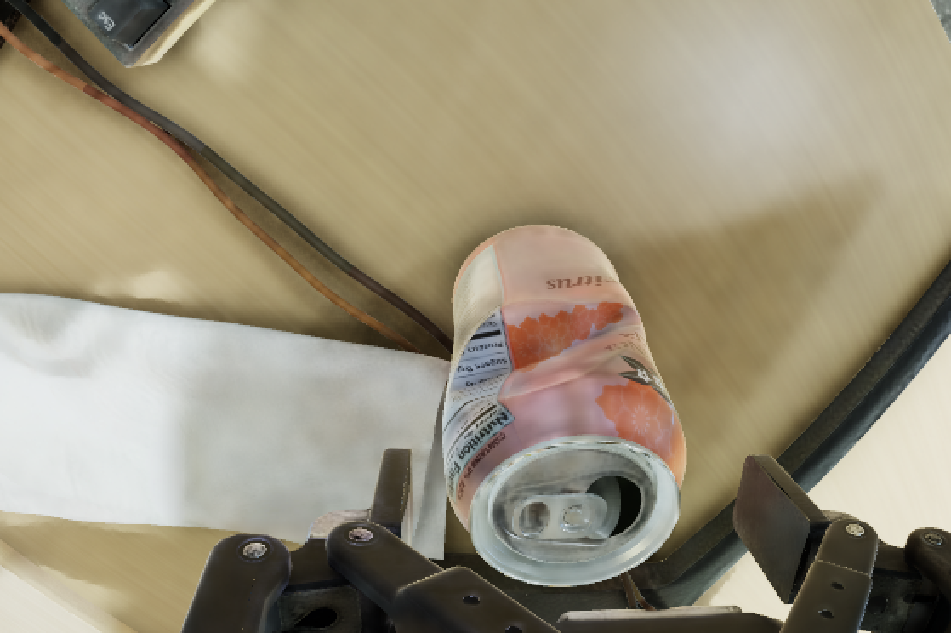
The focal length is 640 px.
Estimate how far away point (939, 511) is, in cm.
31.0
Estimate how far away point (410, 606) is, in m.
0.09
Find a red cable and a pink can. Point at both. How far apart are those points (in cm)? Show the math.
Red cable: at (230, 205), depth ≈ 23.0 cm
Pink can: at (574, 356), depth ≈ 16.8 cm
Gap in the image plane ≈ 12.9 cm
Depth gap = 23.0 − 16.8 = 6.2 cm
Total distance = √(gap in the image plane² + depth gap²) = √(12.9² + 6.2²) = 14.3 cm
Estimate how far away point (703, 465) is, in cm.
29.5
